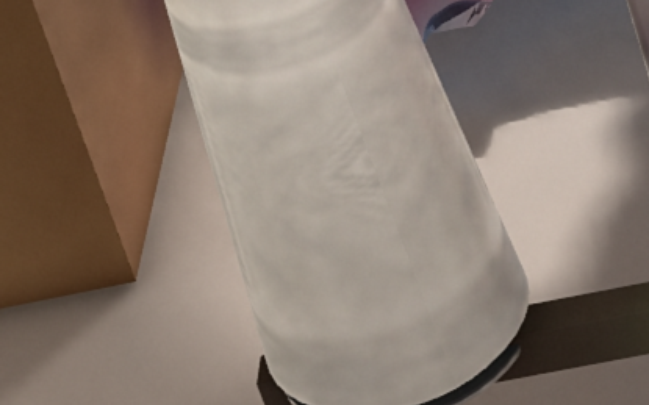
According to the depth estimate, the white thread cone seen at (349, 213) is 98.6 centimeters from the camera.
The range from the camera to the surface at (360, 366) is 101.2 centimeters.
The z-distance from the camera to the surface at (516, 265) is 103.4 centimeters.
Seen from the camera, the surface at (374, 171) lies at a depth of 98.2 centimeters.
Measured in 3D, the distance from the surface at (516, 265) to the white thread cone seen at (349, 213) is 6.8 centimeters.
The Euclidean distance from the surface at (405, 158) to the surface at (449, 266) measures 3.5 centimeters.
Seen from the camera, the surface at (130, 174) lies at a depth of 123.9 centimeters.
